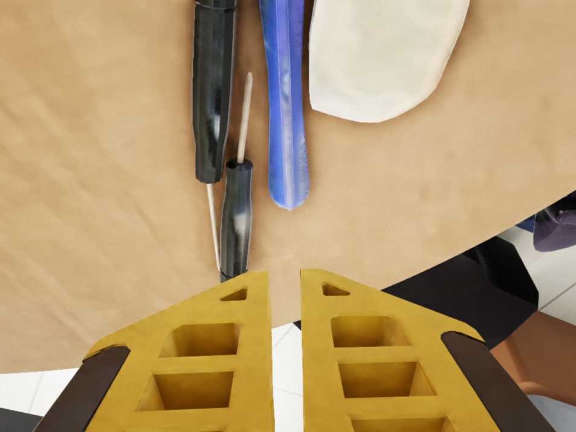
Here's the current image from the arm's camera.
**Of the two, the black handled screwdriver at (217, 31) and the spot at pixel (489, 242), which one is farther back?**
spot at pixel (489, 242)

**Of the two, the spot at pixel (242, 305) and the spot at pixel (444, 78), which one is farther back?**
spot at pixel (444, 78)

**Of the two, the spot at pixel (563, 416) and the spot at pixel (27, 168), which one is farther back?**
spot at pixel (563, 416)

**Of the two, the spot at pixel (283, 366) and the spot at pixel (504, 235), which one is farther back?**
spot at pixel (283, 366)

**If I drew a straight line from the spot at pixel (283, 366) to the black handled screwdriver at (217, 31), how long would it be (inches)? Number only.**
62.4

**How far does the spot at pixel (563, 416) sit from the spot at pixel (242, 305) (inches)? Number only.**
51.4

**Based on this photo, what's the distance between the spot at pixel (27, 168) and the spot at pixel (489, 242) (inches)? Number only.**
45.2

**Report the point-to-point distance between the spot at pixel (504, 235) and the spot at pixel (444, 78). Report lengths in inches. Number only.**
47.7

